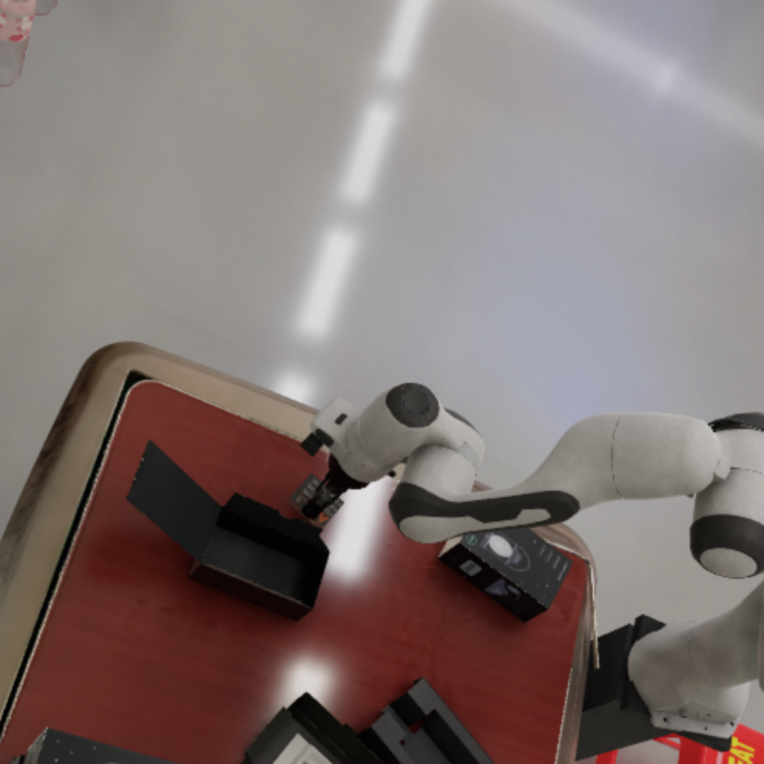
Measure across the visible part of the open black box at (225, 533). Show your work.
True size ≈ 15.1 cm
Edge pixels: (200, 583), (245, 496)
Apparent size = √((245 - 200)² + (583 - 496)²) = 98 px
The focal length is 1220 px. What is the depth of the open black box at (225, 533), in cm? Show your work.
Distance from the camera = focal length × true size / apparent size = 1220 × 15.1 / 98 = 188.0 cm
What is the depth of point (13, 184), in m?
2.80
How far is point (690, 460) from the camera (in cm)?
145.5
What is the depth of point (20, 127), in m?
2.85
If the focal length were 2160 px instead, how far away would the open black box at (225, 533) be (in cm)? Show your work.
Distance from the camera = focal length × true size / apparent size = 2160 × 15.1 / 98 = 332.8 cm
